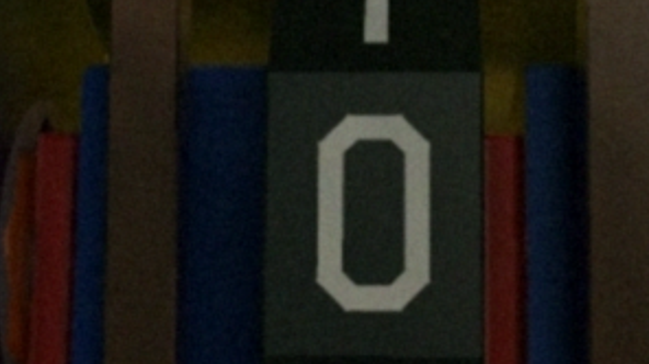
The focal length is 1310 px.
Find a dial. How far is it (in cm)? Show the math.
Position in the image: (347, 84)
Edges: (263, 218), (484, 218)
Size in the image = 484 - 263 = 221 px
Real size: about 1.6 cm
Depth = focal length * real size / size in the image = 1310 * 1.6 / 221 = 9.5 cm
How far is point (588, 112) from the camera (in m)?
0.11
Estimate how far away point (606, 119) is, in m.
0.11
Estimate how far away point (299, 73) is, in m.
0.10
